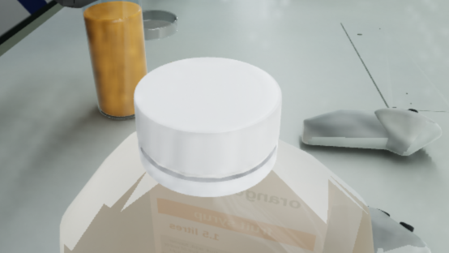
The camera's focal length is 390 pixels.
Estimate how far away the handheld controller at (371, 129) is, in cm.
41.1
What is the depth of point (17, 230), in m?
0.33
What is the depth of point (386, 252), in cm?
26.3
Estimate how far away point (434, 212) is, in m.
0.34
